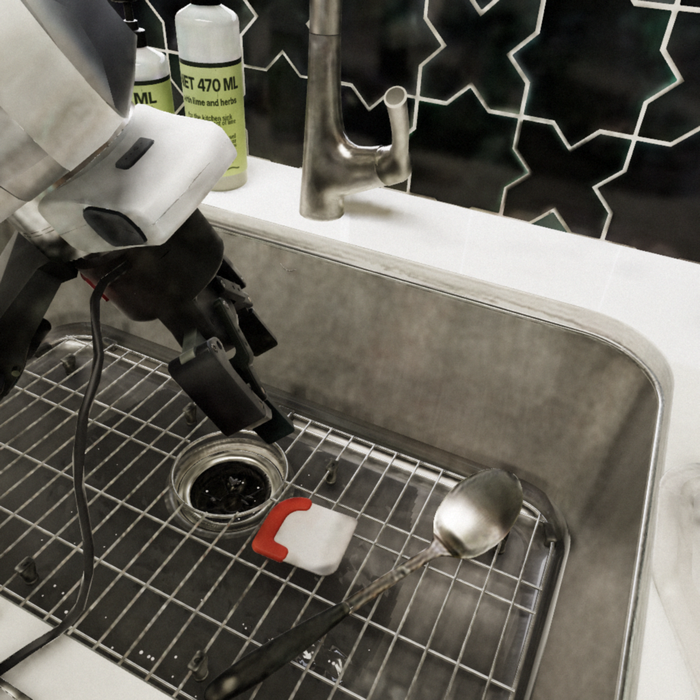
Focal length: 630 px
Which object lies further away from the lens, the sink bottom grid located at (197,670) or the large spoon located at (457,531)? The large spoon is more distant.
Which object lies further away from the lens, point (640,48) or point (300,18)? Point (300,18) is more distant.
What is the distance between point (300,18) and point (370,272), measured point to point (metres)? Roughly 0.28 meters in a straight line.
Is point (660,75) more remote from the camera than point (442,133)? no
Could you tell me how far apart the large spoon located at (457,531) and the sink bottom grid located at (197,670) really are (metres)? My estimate is 0.26 meters.
